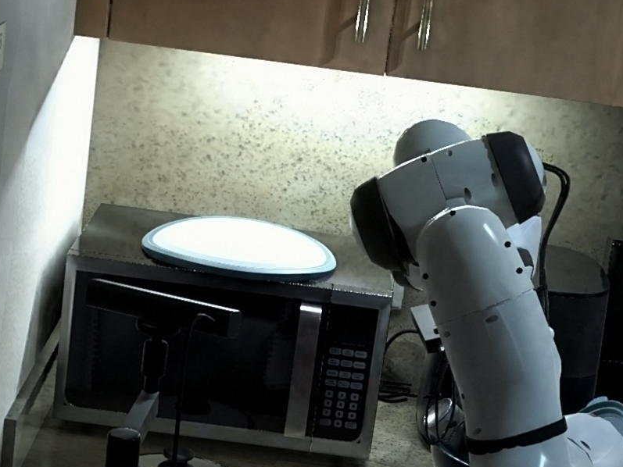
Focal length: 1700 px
From the lens, the surface at column 210, row 406 is about 2.51 m away.
The surface at column 92, row 349 is at a depth of 2.49 m.
The real-world distance between the lid @ column 252, row 258 and the surface at column 37, row 232 is approximately 0.32 m.
The lid @ column 252, row 258 is at a depth of 2.49 m.
Out of the surface at column 37, row 232 and the surface at column 445, row 118, closest to the camera is the surface at column 37, row 232.
